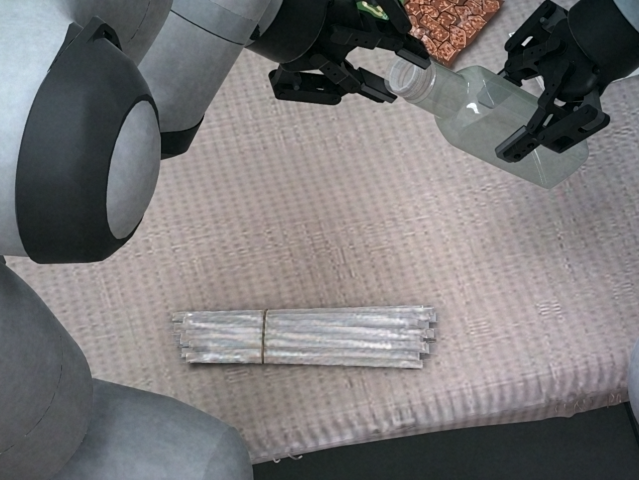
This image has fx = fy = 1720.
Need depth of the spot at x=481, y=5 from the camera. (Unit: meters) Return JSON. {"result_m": 1.77}
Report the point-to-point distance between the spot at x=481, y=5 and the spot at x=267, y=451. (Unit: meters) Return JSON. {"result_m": 0.55}
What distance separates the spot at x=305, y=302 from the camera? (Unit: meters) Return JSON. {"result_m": 1.57}
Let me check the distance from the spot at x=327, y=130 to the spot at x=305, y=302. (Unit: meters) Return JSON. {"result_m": 0.21}
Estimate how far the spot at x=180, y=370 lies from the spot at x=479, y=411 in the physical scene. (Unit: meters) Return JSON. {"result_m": 0.27}
